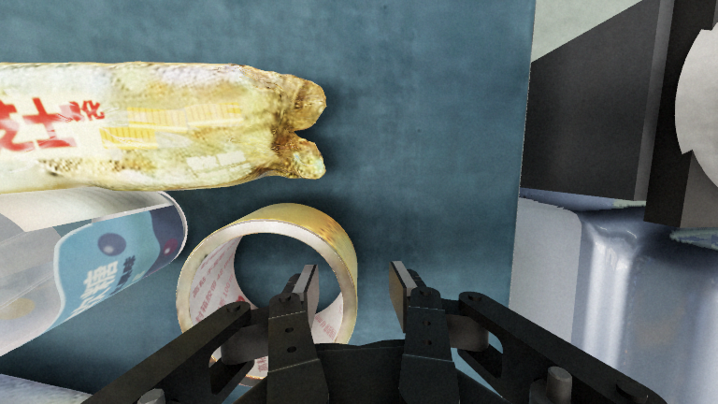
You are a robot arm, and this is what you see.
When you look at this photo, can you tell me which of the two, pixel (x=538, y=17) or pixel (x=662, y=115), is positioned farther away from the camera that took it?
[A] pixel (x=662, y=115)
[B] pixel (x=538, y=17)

B

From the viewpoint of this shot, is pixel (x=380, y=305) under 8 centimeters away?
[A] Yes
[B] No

B

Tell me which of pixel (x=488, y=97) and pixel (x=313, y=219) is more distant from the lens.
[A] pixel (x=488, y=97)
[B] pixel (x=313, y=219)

A

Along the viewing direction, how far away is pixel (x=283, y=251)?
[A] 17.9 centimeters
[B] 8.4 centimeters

A

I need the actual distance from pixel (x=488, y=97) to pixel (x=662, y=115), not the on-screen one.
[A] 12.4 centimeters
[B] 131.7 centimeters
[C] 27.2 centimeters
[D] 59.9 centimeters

A

